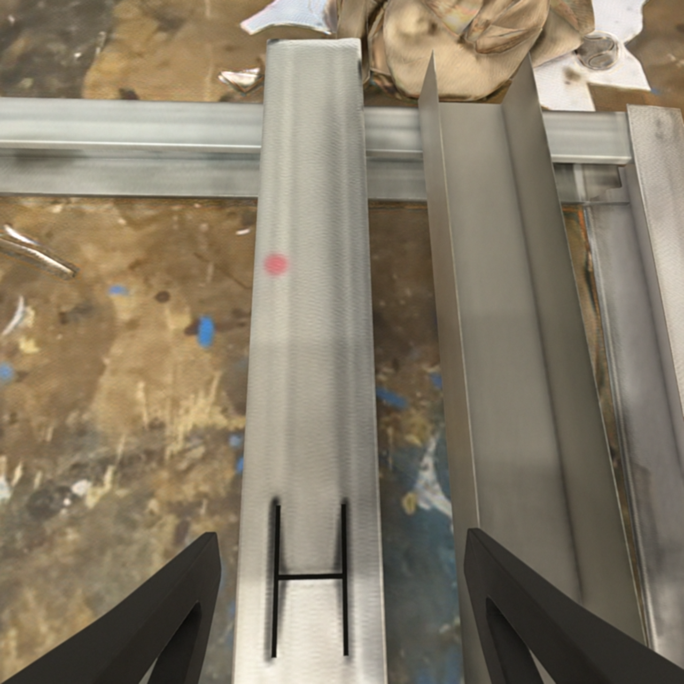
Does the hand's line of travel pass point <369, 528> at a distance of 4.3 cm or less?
yes
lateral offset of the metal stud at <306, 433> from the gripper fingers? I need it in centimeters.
1.3 cm left
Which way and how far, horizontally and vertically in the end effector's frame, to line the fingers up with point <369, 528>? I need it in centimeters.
1.0 cm right and 2.4 cm down
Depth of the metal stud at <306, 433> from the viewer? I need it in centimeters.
around 15.0 cm
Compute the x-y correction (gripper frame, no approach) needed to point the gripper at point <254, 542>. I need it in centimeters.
3.1 cm left and 2.7 cm down
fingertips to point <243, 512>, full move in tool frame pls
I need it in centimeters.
3.5 cm left, 1.9 cm down and 3.6 cm forward
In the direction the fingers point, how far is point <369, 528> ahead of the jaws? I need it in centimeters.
around 3.3 cm
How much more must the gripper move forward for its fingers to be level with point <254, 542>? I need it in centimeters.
around 3.1 cm
